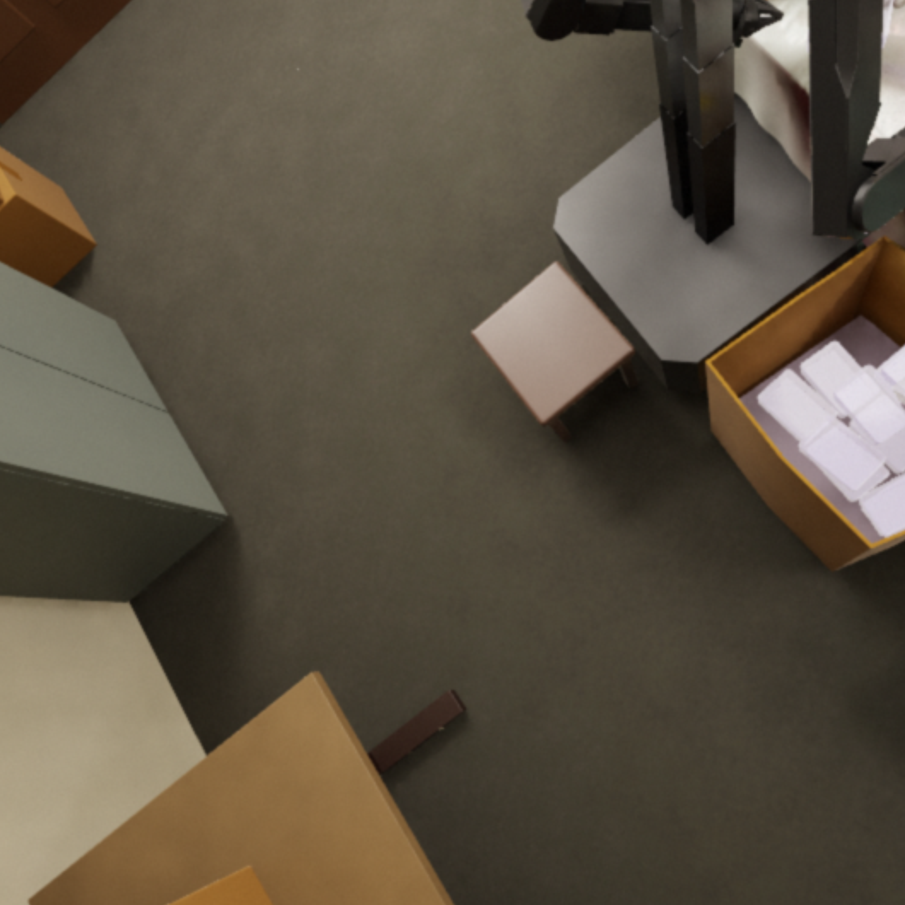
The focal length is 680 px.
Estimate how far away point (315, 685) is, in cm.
126.2
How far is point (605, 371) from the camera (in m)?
1.699
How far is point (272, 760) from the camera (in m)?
1.259
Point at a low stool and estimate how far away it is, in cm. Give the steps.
Pixel: (555, 333)
Endpoints: (514, 389), (605, 315)
Apparent size = √((605 − 514)² + (389 − 315)²) = 117 px
Physical size ≈ 29.5 cm
Distance = focal length × physical size / apparent size = 680 × 29.5 / 117 = 171.5 cm
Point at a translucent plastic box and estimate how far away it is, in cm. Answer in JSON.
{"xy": [791, 408], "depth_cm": 156.9}
